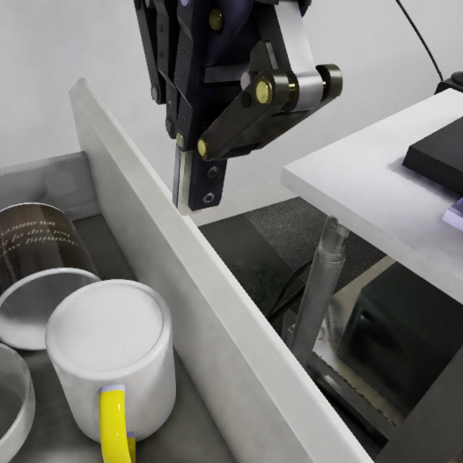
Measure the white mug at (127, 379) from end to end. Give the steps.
Real span ~ 12.1 cm
Opposite edges: (89, 284), (150, 434)
Apparent span = sqrt((150 - 89)**2 + (434 - 284)**2) = 162 px
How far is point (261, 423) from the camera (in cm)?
24.0
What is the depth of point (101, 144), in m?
0.387
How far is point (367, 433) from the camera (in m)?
0.796
